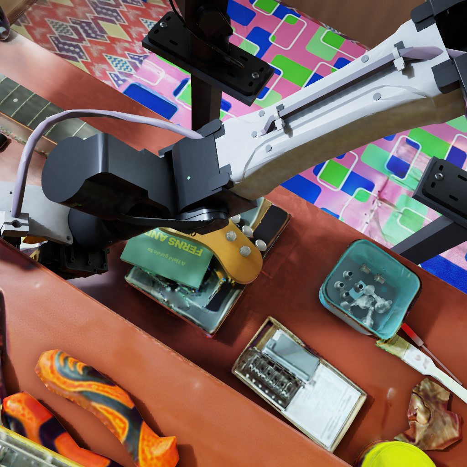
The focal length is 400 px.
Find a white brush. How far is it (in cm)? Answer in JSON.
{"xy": [401, 344], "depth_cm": 53.8}
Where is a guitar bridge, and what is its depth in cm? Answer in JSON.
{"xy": [252, 368], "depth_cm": 50.8}
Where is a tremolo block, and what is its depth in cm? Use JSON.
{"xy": [289, 354], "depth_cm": 51.1}
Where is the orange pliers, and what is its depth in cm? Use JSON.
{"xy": [77, 386], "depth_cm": 23.6}
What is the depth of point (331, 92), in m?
0.282
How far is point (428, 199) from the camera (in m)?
0.610
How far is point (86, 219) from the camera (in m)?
0.405
